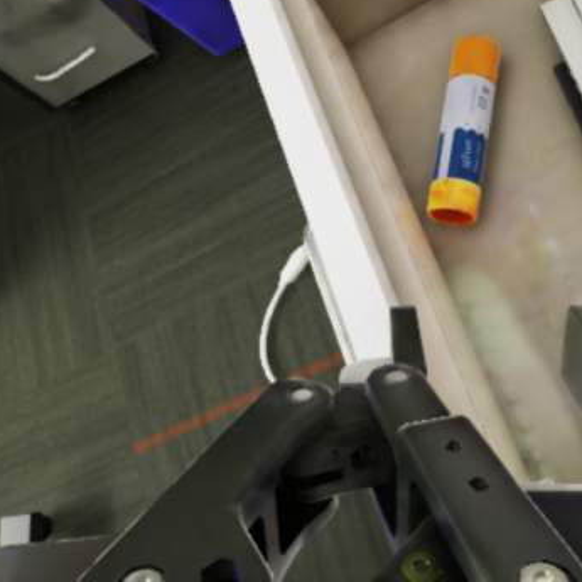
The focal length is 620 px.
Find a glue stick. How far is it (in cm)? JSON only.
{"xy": [459, 186], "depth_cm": 32.3}
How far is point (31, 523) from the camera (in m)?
1.142
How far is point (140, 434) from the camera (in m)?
1.210
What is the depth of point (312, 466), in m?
0.117
